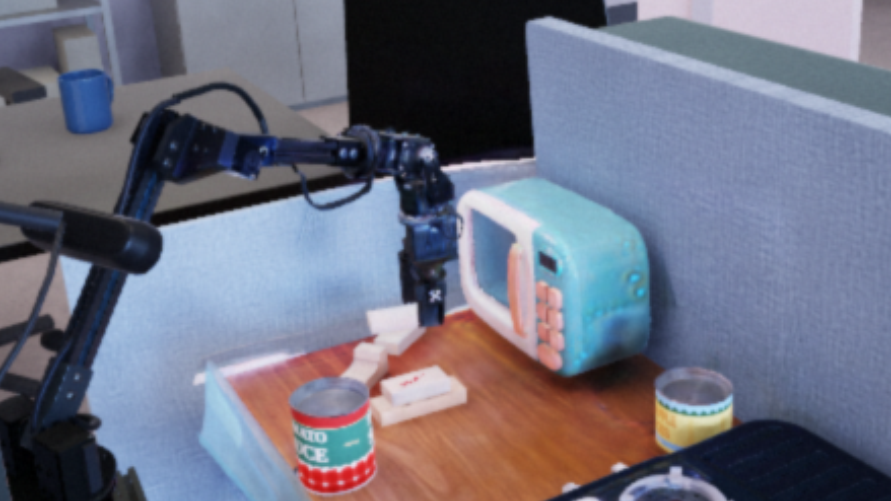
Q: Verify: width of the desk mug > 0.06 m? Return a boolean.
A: True
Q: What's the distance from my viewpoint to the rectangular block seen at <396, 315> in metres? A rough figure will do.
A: Roughly 1.3 m.
